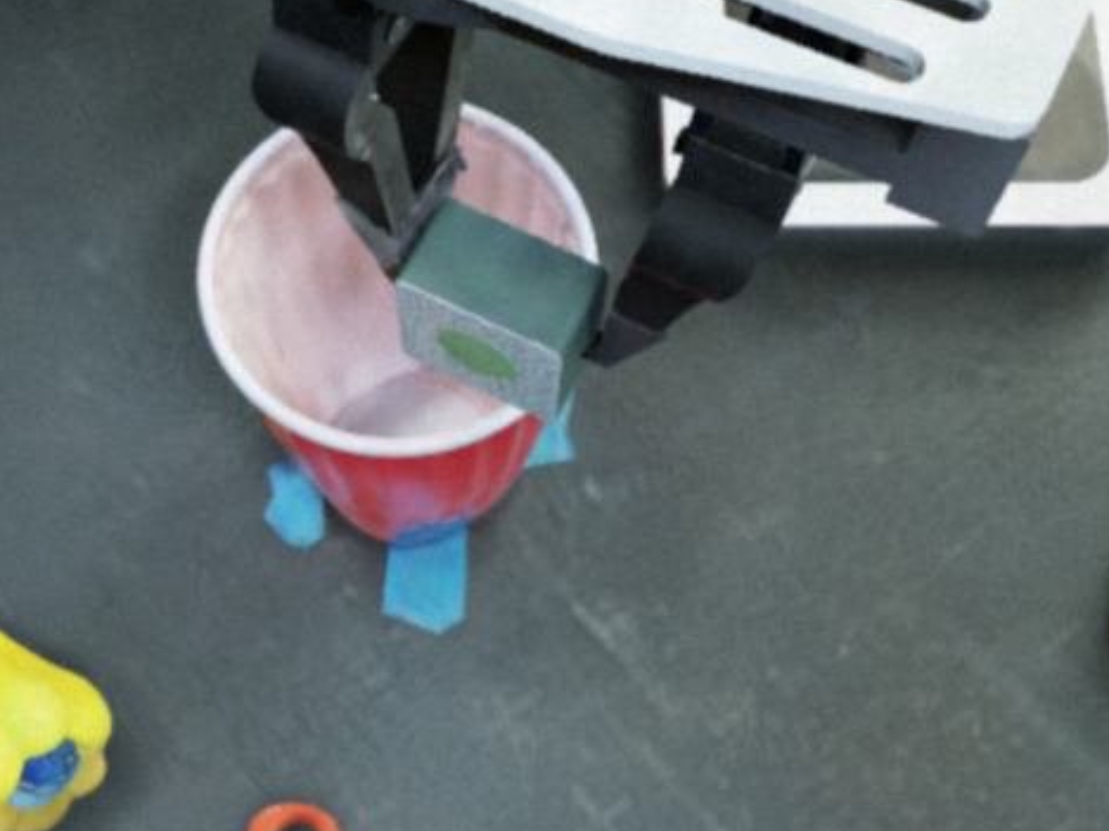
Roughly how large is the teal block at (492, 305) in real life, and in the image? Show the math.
Real span ~ 4.0 cm
Edges: (405, 264), (584, 349)
Apparent span = sqrt((584 - 405)**2 + (349 - 264)**2) = 198 px
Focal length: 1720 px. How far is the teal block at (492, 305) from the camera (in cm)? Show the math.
Depth = focal length * real span / apparent span = 1720 * 4.0 / 198 = 34.7 cm
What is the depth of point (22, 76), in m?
0.591
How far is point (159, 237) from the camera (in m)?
0.565
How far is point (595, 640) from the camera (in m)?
0.508
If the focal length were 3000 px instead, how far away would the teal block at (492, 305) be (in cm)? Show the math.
Depth = focal length * real span / apparent span = 3000 * 4.0 / 198 = 60.6 cm
